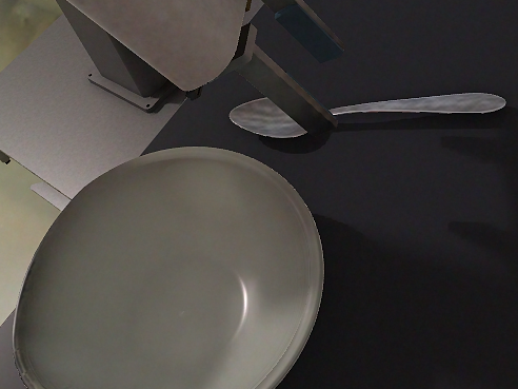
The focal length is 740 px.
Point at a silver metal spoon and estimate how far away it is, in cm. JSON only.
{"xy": [485, 102], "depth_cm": 53.6}
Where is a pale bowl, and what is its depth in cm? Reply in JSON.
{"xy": [238, 271], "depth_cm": 51.4}
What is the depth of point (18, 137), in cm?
132.7
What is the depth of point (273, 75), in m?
0.443
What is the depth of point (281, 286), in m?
0.480
